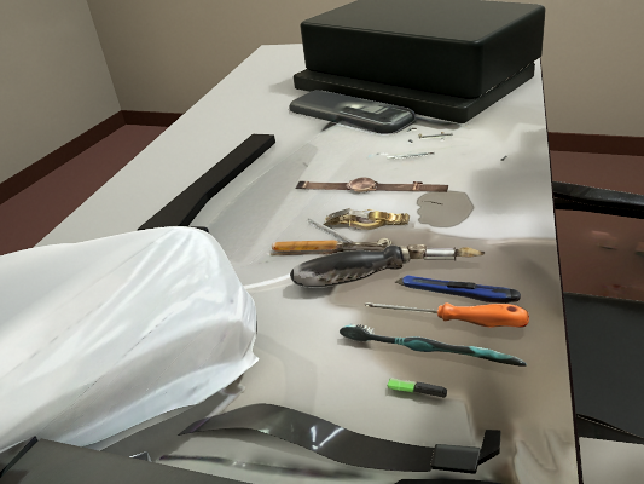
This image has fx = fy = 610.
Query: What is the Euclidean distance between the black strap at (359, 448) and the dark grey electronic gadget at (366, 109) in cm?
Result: 72.4
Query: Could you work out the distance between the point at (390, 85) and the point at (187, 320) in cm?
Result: 75.5
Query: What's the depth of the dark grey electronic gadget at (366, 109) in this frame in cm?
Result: 110.3
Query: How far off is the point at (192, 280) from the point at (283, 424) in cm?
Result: 15.4
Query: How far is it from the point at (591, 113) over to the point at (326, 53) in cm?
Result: 162.6
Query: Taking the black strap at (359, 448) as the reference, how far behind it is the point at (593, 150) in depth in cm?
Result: 198.7
